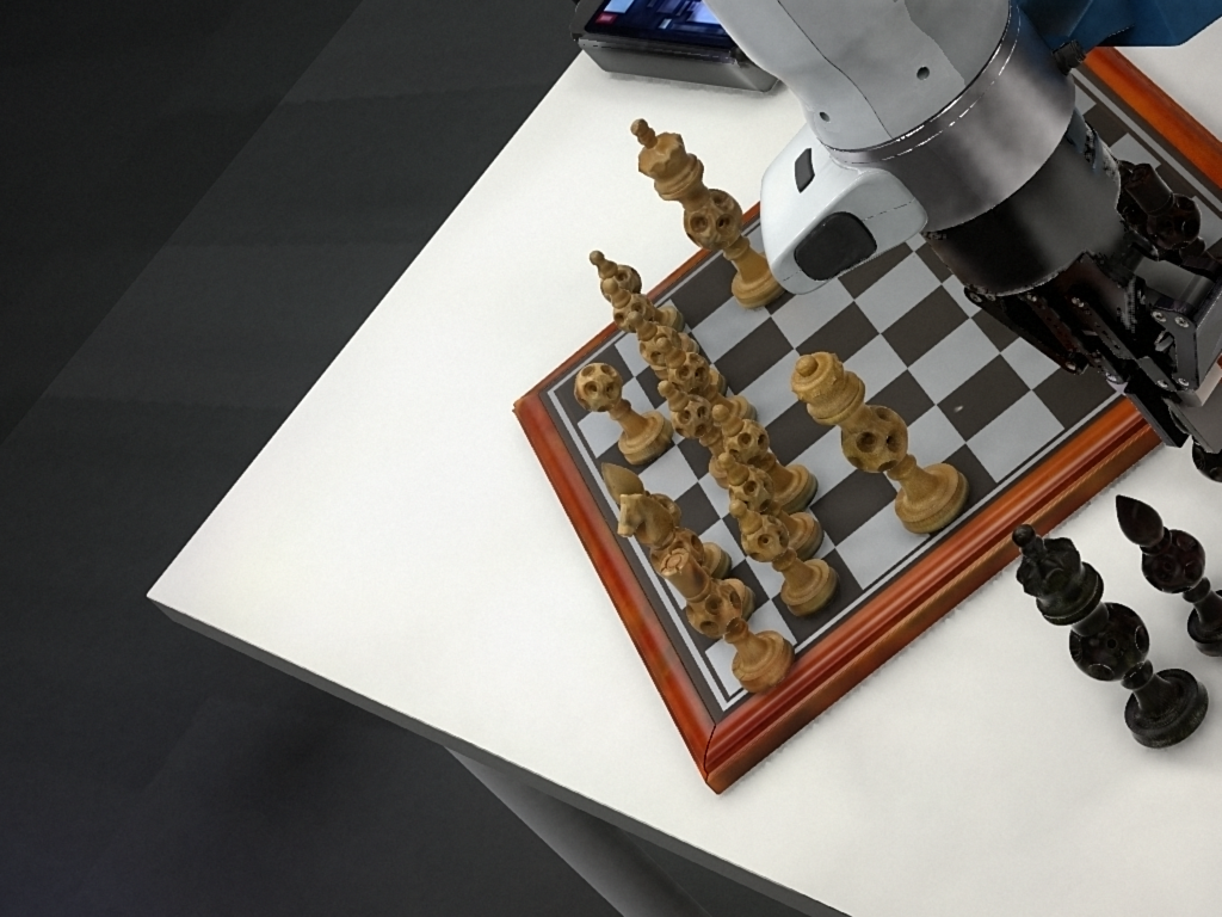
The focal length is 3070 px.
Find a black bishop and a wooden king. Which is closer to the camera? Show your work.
Black bishop: pixel (1174, 549), depth ≈ 124.0 cm
Wooden king: pixel (682, 178), depth ≈ 156.6 cm
Depths: 124.0 < 156.6
Closer: black bishop
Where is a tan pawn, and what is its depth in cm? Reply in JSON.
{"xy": [798, 586], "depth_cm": 141.4}
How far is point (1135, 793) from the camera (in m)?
1.246
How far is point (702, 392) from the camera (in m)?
1.532
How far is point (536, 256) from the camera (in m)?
1.829
